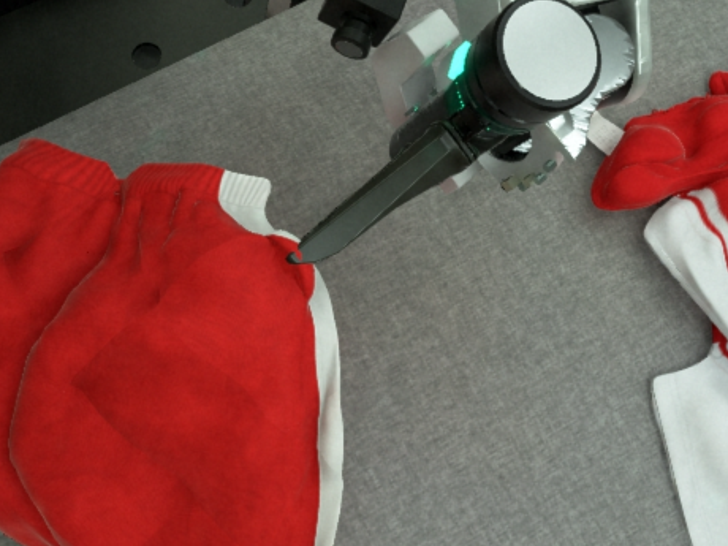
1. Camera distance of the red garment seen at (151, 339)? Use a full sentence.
Seen from the camera, the red garment seen at (151, 339) lies at a depth of 303 millimetres.
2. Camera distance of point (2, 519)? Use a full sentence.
Seen from the camera, point (2, 519) lies at a depth of 367 millimetres.
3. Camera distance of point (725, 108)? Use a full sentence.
Seen from the camera, point (725, 108) lies at a depth of 498 millimetres.
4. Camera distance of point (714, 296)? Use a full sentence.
Seen from the camera, point (714, 296) lies at a depth of 457 millimetres.
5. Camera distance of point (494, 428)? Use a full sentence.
Seen from the camera, point (494, 428) lies at a depth of 456 millimetres.
